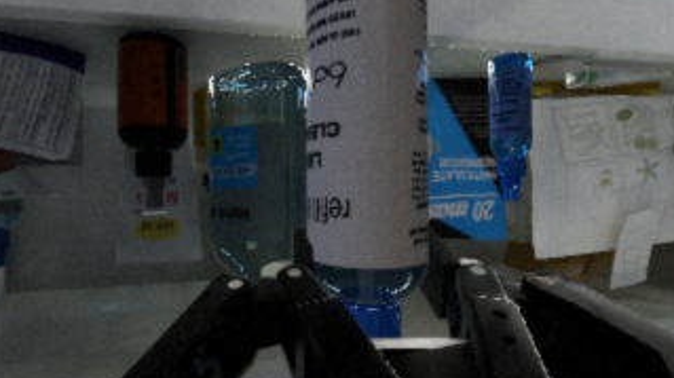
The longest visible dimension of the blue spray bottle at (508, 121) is 0.087 meters.
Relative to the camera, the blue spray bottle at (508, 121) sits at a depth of 0.318 meters.
